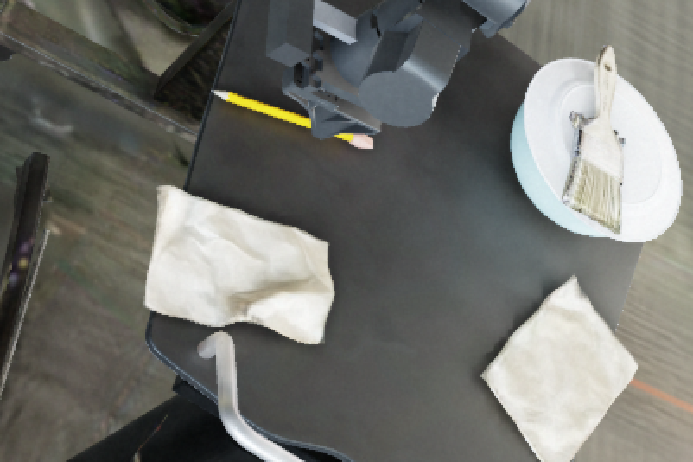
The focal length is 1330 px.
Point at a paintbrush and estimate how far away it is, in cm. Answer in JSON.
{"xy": [603, 172], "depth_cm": 122.9}
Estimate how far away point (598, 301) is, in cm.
127.9
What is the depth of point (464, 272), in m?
1.21
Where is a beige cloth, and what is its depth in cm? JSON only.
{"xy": [552, 412], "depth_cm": 117.8}
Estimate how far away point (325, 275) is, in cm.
111.9
